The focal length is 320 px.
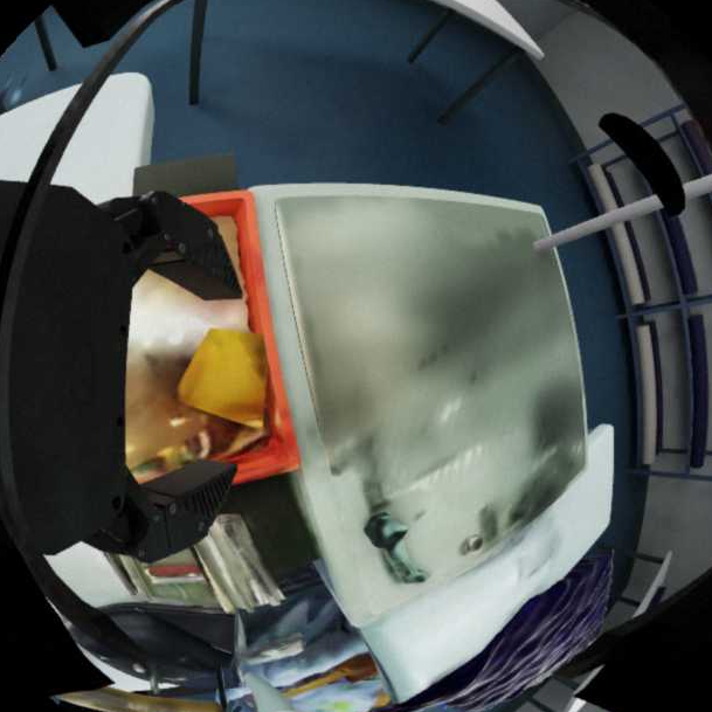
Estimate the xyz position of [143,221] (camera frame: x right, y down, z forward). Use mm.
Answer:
(-83, -52, 96)

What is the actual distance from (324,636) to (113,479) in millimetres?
541

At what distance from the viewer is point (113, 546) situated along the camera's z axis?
0.07 meters

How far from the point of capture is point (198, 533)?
0.12 meters

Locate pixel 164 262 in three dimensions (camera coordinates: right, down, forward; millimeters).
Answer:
(-86, -42, 120)

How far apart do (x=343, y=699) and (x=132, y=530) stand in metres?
0.80

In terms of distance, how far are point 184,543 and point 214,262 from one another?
13.6 cm

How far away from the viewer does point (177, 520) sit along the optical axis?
4.22 inches

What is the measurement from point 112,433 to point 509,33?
1.63 m

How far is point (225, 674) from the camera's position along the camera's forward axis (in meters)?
0.20

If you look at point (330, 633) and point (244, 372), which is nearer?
point (244, 372)

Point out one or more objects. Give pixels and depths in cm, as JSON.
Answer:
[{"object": "flat yellow scrap", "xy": [237, 378], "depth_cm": 24.1}, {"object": "pale cloth", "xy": [359, 698], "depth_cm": 43.1}]

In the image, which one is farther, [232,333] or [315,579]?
[315,579]

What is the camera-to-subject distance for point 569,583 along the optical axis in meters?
0.46

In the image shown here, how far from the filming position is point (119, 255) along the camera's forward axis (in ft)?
0.21

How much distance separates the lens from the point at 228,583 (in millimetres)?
233

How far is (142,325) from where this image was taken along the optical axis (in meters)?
0.21

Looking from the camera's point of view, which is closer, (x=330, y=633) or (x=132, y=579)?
(x=132, y=579)
